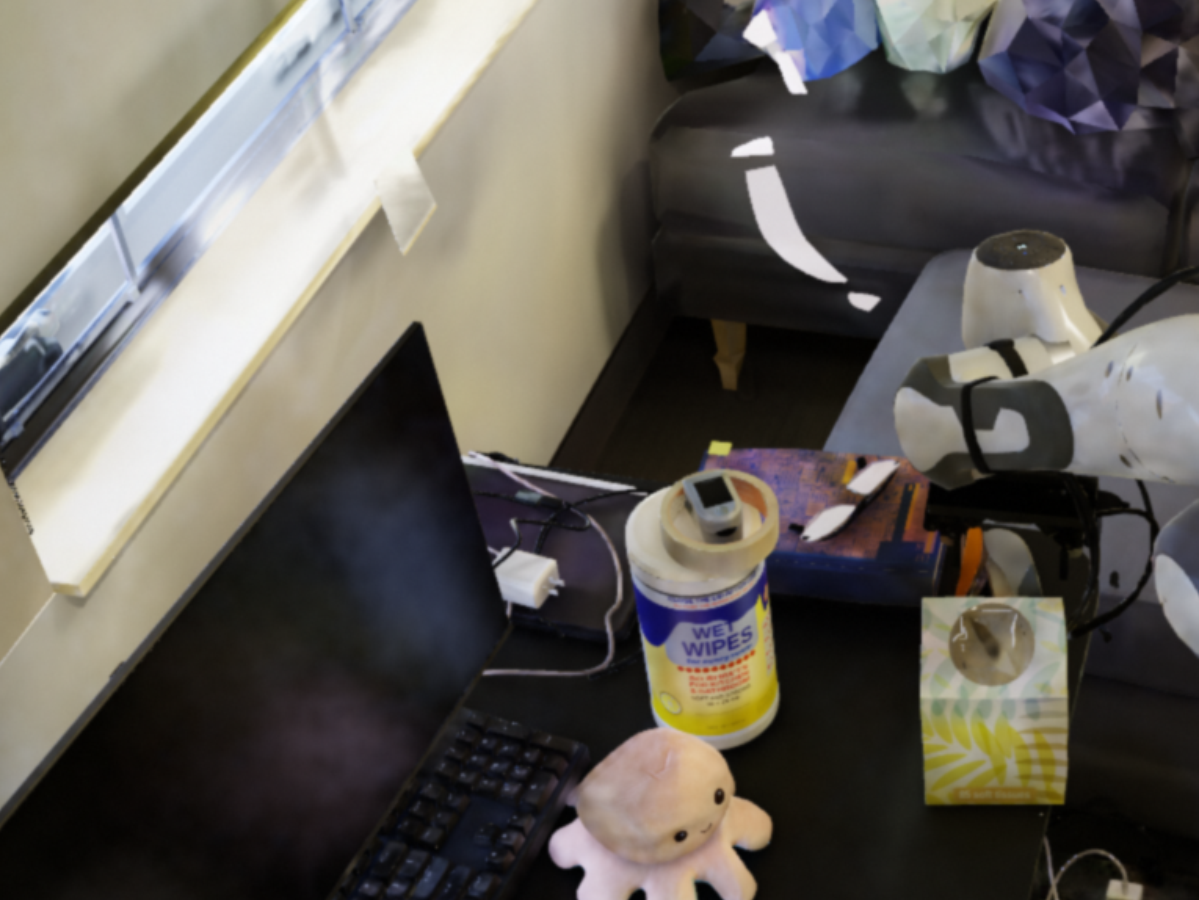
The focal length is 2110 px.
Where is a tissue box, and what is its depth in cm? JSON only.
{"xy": [969, 731], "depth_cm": 164.8}
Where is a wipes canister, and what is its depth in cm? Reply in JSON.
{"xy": [696, 671], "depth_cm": 169.7}
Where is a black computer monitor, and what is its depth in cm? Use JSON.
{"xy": [207, 870], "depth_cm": 140.0}
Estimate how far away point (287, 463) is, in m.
2.266
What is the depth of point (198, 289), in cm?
219.8
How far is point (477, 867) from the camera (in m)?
1.655
